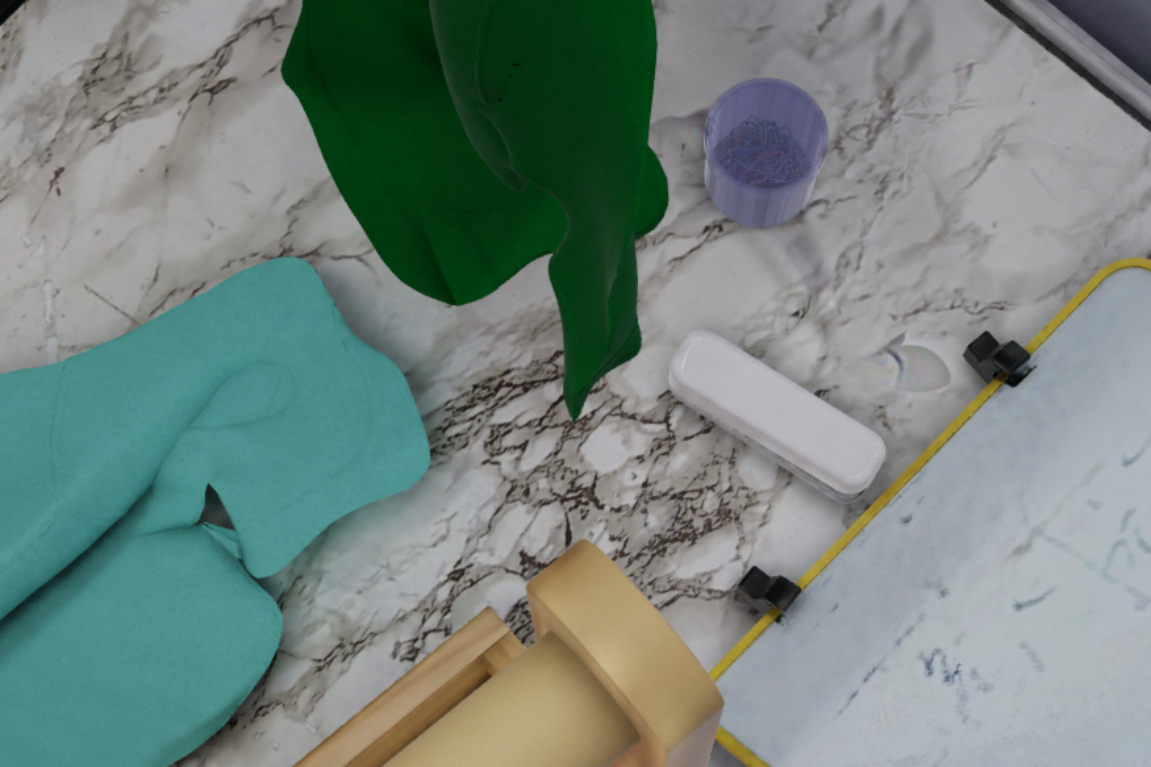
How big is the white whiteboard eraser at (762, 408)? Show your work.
Physical size ≈ 10.7 cm
Edge pixels: (673, 353), (873, 478)
Size in the image = sqrt((873 - 673)^2 + (478 - 353)^2) = 236 px
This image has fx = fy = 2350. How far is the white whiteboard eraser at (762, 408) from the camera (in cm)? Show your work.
Depth = focal length * physical size / size in the image = 2350 * 10.7 / 236 = 106.5 cm
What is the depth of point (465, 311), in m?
1.106
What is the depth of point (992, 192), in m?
1.126
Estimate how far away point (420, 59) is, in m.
0.969
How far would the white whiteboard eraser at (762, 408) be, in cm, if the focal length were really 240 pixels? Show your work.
Depth = focal length * physical size / size in the image = 240 * 10.7 / 236 = 10.9 cm
